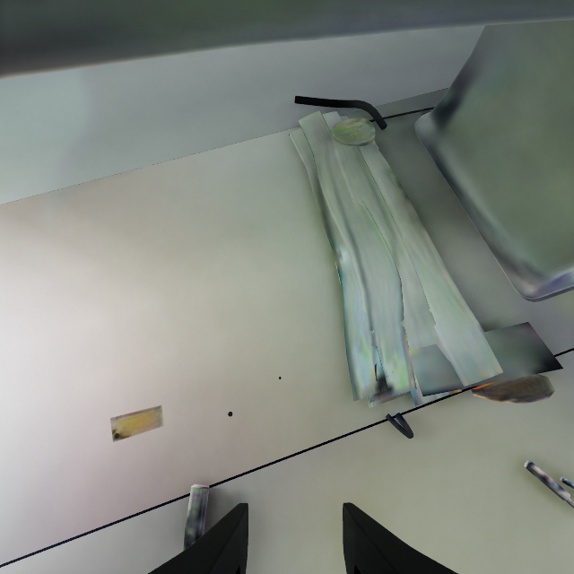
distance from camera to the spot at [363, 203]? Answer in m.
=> 0.153 m
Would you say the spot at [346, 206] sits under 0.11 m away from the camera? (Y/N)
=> N
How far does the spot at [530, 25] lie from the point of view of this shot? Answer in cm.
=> 11.0 cm
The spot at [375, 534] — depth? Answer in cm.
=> 6.3 cm
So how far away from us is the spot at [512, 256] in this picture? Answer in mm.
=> 148 mm
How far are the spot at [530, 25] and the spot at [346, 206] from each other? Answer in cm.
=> 9.4 cm
